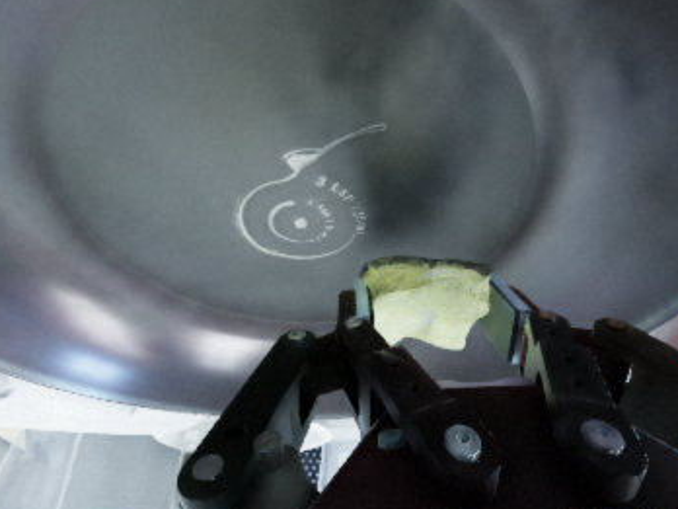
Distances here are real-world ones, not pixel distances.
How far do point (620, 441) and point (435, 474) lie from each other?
0.03 metres

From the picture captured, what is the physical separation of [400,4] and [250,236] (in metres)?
0.12

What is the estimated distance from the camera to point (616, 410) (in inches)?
2.77

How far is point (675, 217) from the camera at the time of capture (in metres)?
0.13

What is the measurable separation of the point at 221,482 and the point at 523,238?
17.7 centimetres

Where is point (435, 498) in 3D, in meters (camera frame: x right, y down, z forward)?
(0.018, 0.044, 0.064)

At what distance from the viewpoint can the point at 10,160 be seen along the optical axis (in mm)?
151

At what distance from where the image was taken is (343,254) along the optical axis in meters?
0.20

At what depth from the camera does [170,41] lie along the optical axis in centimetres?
11.7

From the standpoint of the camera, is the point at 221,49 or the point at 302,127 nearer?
the point at 221,49

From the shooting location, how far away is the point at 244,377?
265 mm

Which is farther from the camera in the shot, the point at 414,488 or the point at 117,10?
the point at 117,10

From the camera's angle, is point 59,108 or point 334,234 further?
point 334,234

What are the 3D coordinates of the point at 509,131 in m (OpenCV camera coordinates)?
(0.065, -0.046, 0.140)

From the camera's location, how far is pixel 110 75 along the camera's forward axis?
125 mm

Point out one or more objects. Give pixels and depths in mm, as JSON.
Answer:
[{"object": "yellow green sponge", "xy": [454, 297], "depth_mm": 151}]

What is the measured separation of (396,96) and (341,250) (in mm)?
86

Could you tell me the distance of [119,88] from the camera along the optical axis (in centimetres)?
12.8
